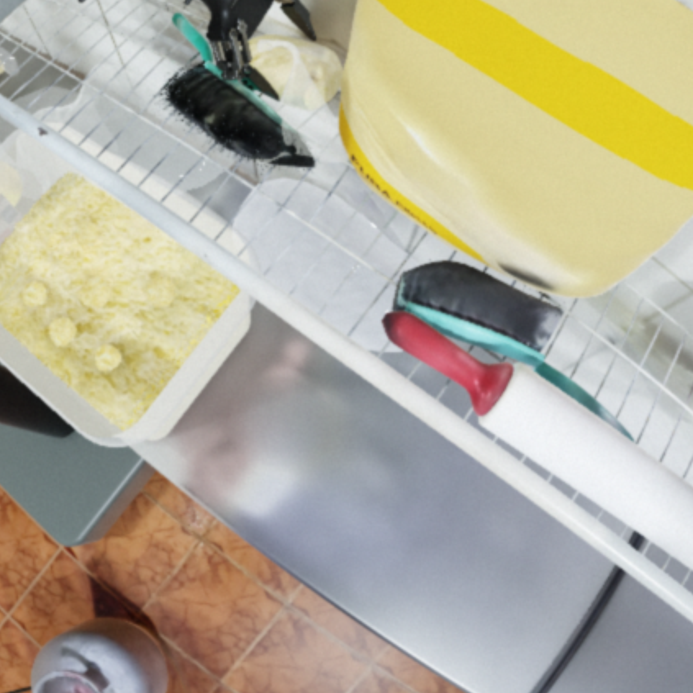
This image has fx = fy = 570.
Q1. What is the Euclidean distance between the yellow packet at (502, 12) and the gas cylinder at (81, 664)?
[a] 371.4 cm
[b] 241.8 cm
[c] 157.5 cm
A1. c

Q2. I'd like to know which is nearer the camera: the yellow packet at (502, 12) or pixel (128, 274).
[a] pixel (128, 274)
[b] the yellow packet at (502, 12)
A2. b

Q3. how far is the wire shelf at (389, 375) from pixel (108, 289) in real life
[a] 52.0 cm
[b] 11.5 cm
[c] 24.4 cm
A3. a

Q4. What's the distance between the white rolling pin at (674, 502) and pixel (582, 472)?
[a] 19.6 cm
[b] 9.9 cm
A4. b

